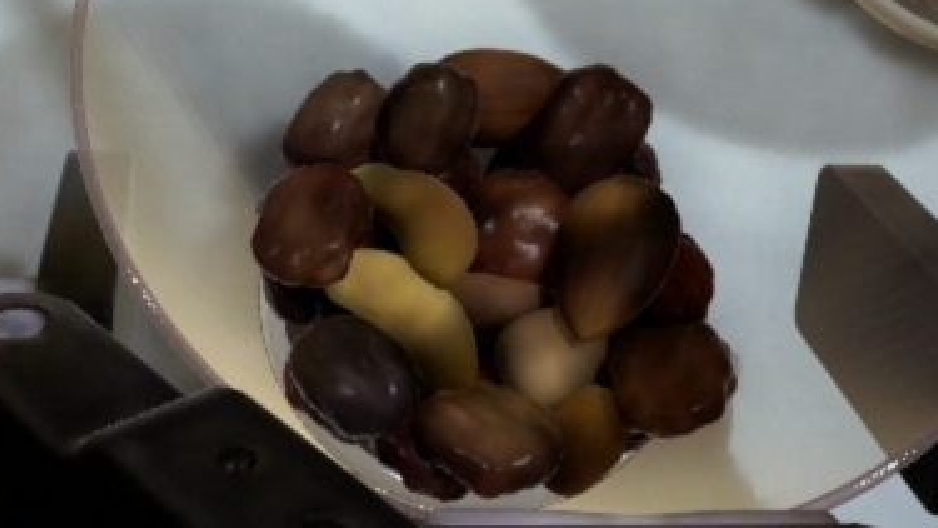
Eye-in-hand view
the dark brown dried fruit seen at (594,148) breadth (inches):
0.5
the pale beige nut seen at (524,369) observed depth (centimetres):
16.7
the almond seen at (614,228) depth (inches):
6.7
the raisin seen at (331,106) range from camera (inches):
7.0
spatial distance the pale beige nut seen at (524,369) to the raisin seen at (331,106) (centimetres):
3.9
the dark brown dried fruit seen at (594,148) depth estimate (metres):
0.178
